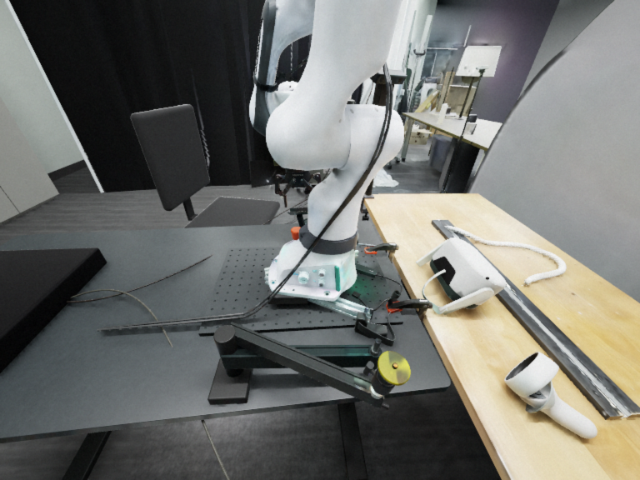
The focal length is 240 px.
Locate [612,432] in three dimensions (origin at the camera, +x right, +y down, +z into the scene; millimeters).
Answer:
(489, 323, 410)

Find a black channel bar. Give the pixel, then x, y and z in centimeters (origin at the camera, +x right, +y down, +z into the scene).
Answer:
[587,371], at (53.0, 26.0, 48.5)

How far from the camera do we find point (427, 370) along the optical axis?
481mm

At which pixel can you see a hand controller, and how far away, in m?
(535, 387), 0.400 m

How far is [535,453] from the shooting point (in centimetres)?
38.4

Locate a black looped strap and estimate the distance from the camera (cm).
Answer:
[372,332], 51.3 cm

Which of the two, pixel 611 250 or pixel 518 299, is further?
pixel 611 250

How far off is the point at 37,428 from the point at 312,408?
35.90 inches

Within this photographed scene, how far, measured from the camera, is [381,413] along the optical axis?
1.06 m

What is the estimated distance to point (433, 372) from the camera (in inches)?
18.80

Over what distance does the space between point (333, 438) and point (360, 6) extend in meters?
1.28

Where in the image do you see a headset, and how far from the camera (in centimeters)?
[452,270], 61.1 centimeters

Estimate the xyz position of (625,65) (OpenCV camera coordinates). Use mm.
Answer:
(1016, -581, 813)

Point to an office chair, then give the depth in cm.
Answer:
[172,152], 125.8 cm

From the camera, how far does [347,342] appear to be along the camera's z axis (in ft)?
1.73

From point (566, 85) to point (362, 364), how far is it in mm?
1395

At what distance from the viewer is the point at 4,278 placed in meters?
0.57

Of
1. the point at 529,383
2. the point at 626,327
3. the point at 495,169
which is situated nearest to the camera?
the point at 529,383

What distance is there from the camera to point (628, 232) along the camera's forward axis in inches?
31.24

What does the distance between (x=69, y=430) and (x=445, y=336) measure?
0.71 meters

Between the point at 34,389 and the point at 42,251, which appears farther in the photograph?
the point at 42,251

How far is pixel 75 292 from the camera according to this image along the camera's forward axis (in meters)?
0.61

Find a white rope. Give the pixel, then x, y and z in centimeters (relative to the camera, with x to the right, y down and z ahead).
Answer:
[558, 271], at (71.2, 9.3, 72.9)
